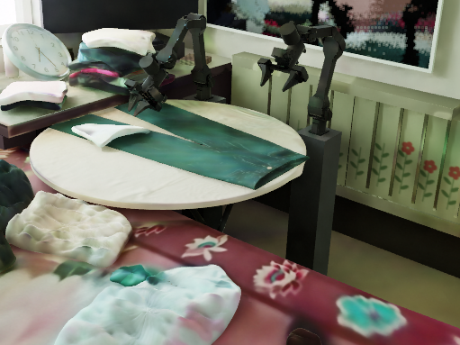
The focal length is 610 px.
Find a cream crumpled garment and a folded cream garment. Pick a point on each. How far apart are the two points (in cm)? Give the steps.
Cream crumpled garment: at (28, 231), depth ≈ 165.3 cm
Folded cream garment: at (127, 42), depth ≈ 249.2 cm
Difference in the image plane ≈ 63.1 cm
Depth difference = 249.2 - 165.3 = 83.9 cm
Total distance = √(difference in the image plane² + depth difference²) = √(63.1² + 83.9²) = 105.0 cm
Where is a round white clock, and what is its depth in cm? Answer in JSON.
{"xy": [24, 39], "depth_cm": 264.9}
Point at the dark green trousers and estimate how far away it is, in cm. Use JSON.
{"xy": [230, 153], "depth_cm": 218.2}
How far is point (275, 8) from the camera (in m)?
2.994
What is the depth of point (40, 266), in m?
1.581
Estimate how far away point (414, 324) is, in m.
1.465
